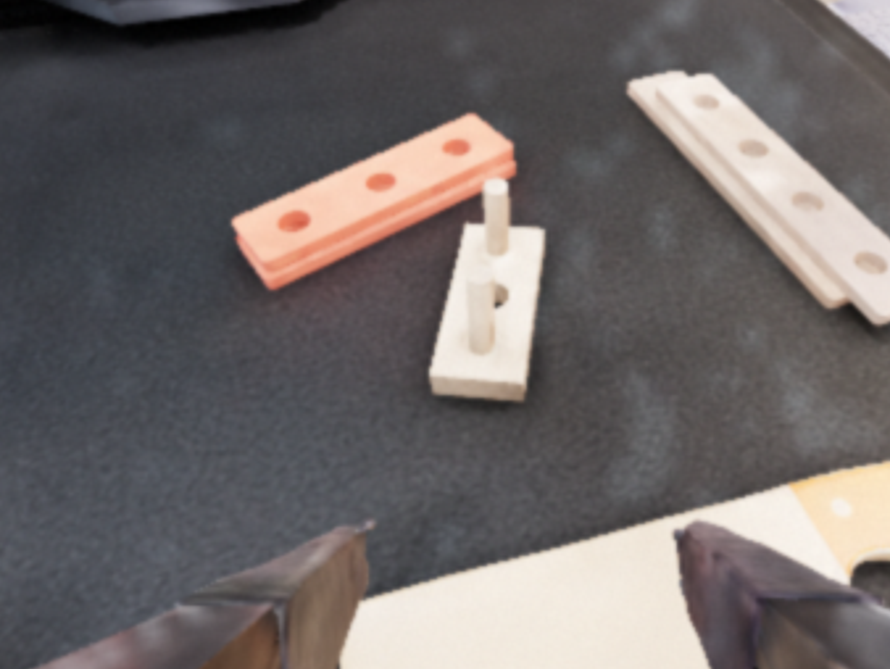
How far is the block located at 430,209 in front of your fingers, counting only the gripper's forward direction, in inches? Use a full sentence. -> Along the gripper's pointing direction, the block located at 430,209 lies ahead of the fingertips by 7 inches.
Aligning with the perforated block located at 343,193. Lateral correction? Vertical correction, in inches? Use a full sentence. -> In its own frame, the gripper should go toward the perforated block located at 343,193 by 3 inches left and 1 inch up.
Straight-line distance, gripper fingertips to the surface at 836,377, in inches? Use a full sentence. -> Measured from the fingertips, the surface at 836,377 is 6 inches away.
does the gripper need to shift left to line up with the block located at 430,209 -> yes
What two moves in the plane at right angles to the fingers would put the TCP in line with the wooden block located at 886,301, in inches? Use a full sentence. -> Aligning the claw with the wooden block located at 886,301 in the gripper's own frame takes 5 inches right and 0 inches up.
